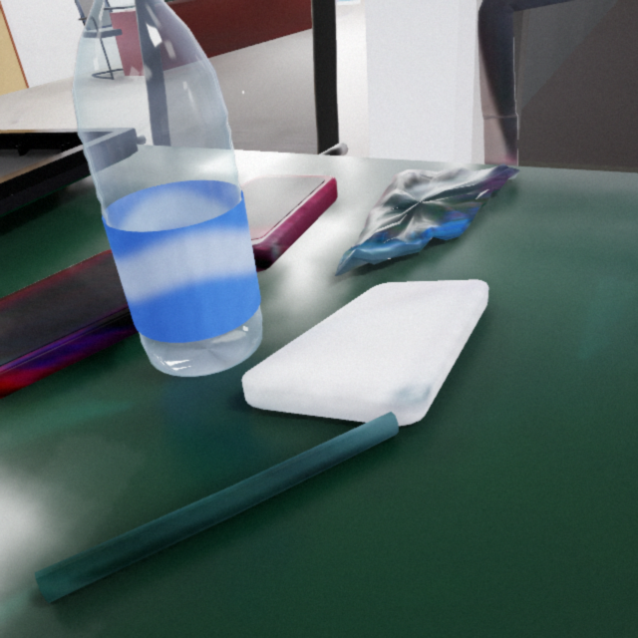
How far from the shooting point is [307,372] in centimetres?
27.5

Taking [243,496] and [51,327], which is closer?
[243,496]

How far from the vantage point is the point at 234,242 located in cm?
28.1

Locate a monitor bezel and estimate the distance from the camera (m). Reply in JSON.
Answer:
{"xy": [28, 176], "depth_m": 0.512}

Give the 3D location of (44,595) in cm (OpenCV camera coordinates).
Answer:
(-9.4, 9.5, 20.2)

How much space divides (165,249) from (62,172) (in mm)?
346

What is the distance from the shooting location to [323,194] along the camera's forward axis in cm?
48.3

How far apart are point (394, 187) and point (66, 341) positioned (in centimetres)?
29.2

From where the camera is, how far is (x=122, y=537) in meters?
0.212

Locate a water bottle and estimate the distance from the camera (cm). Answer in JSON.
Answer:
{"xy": [128, 101], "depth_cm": 23.3}

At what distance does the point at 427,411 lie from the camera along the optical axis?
0.269 m

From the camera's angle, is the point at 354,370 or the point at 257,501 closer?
the point at 257,501

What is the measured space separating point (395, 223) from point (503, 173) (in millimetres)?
127

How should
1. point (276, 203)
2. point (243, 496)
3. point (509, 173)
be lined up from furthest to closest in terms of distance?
1. point (509, 173)
2. point (276, 203)
3. point (243, 496)

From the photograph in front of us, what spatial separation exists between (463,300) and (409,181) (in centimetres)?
20.3

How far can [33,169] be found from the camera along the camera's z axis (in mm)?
517

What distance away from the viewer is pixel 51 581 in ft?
0.660

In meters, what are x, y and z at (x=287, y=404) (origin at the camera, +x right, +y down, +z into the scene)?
(-0.015, 0.040, 0.275)

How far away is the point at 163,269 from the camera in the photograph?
0.884ft

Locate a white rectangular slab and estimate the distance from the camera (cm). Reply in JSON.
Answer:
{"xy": [433, 322], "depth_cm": 30.4}
